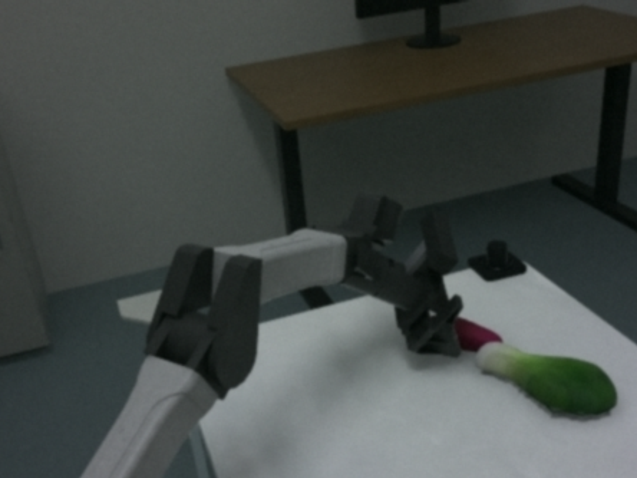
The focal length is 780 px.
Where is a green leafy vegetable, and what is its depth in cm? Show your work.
Location: (548, 383)
Edge pixels: (476, 366), (616, 396)
Apparent span = √((616 - 476)² + (396 - 366)²) = 143 px
Real span ≈ 17.8 cm
Distance from the camera = focal length · real span / apparent span = 780 · 17.8 / 143 = 97.1 cm
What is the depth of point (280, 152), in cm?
260.8
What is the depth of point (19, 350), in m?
2.56
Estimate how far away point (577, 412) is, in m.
0.93
